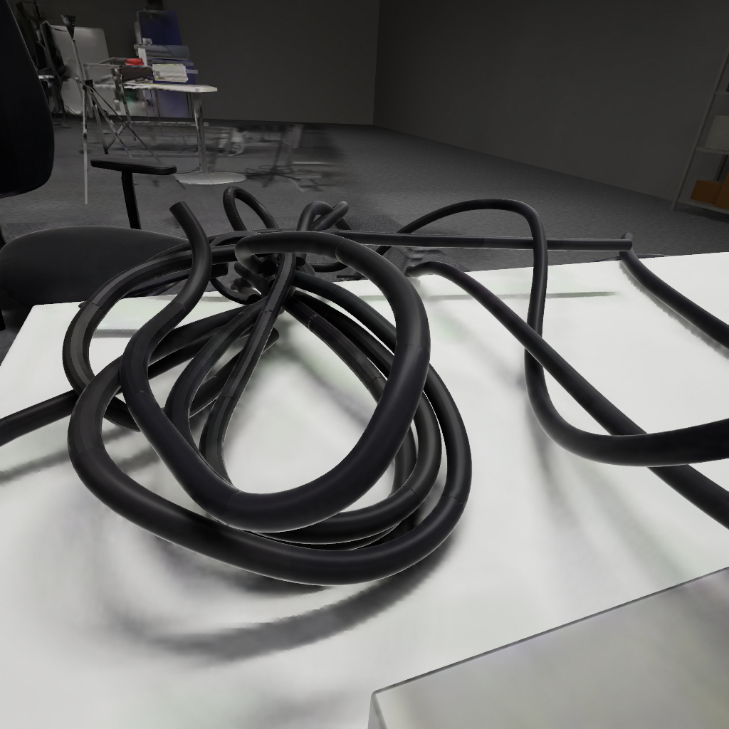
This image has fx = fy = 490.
Of the spot at (525,332) and the spot at (166,425), the camera is farther from the spot at (525,332).
The camera is separated from the spot at (685,727) by 0.062 m.
Between the spot at (413,705) and the spot at (25,296), the greater distance from the camera belongs to the spot at (25,296).
The depth of the spot at (139,283) is 0.138 m.
The camera is separated from the spot at (399,235) by 0.205 m.
